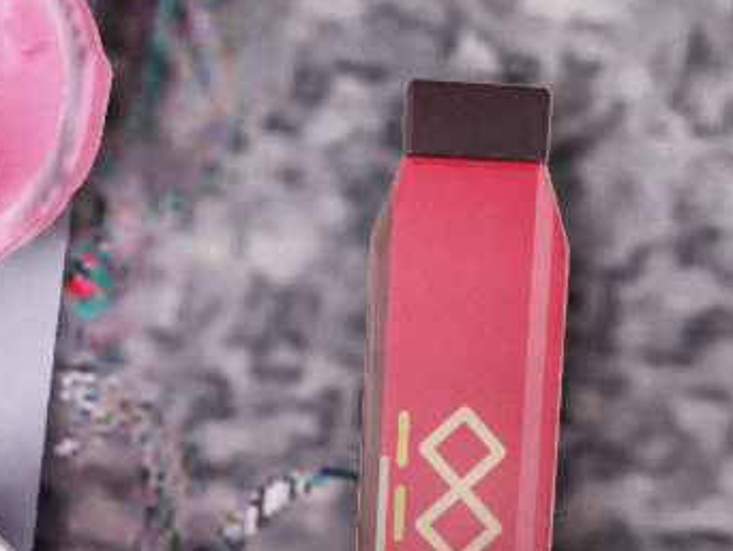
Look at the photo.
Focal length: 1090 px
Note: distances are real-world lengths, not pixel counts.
* **the point at (436, 339) / the point at (253, 236) distance:** 2.3 cm
* **the point at (174, 363) / the point at (455, 547) distance:** 3.4 cm
* **the point at (125, 149) / the point at (181, 174) distance:** 0.6 cm
* **lens-to-point at (181, 174) distance:** 11.1 cm
* **the point at (125, 149) distance from lens:** 11.2 cm
